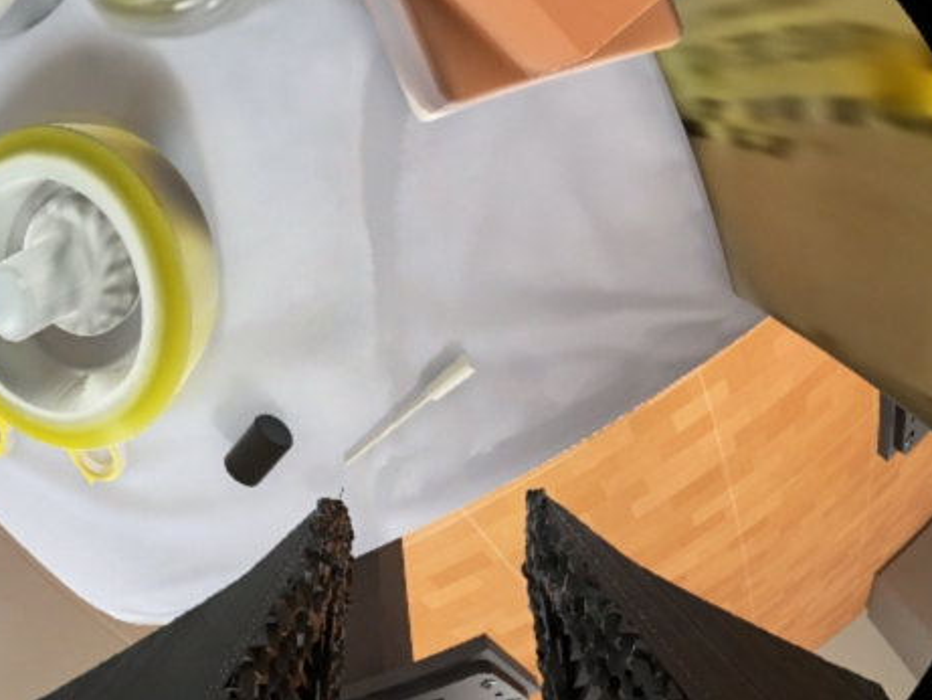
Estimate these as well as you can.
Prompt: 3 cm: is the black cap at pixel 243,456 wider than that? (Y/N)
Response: N

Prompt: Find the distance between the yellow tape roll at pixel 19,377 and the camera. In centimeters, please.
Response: 14.6 cm

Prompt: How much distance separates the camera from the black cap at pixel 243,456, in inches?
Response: 7.0 in

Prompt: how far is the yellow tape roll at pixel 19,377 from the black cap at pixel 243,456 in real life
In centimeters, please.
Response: 9.7 cm

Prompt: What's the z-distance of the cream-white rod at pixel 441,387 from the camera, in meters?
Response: 0.187 m

